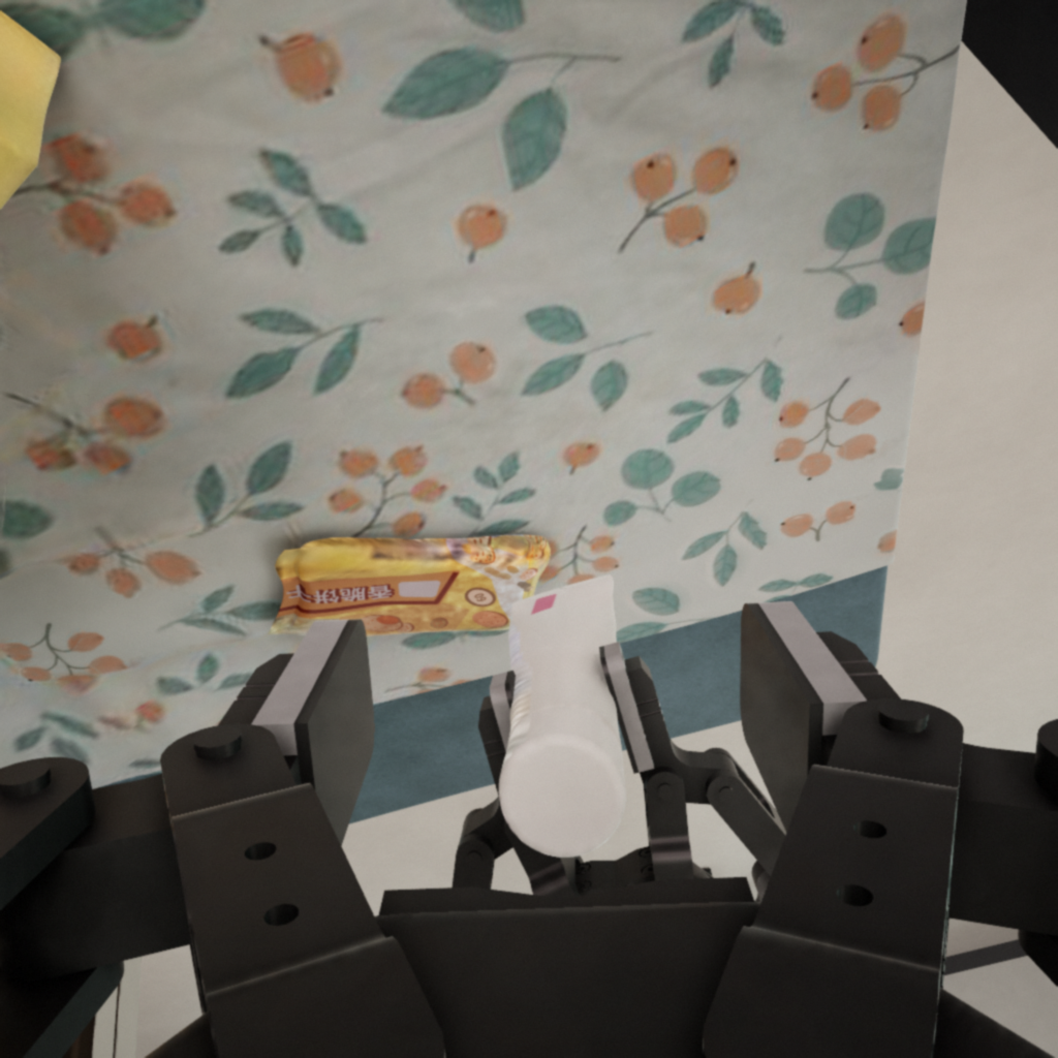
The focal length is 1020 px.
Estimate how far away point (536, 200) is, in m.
0.434
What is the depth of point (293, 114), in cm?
38.6
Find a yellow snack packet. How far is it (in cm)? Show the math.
Location: (335, 581)
Endpoints: (283, 587), (536, 584)
Size in pixels = √((536 − 283)² + (587 − 584)²) = 253 px
True size ≈ 15.1 cm
Depth = focal length × true size / size in pixels = 1020 × 15.1 / 253 = 60.9 cm
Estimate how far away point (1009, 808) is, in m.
0.101
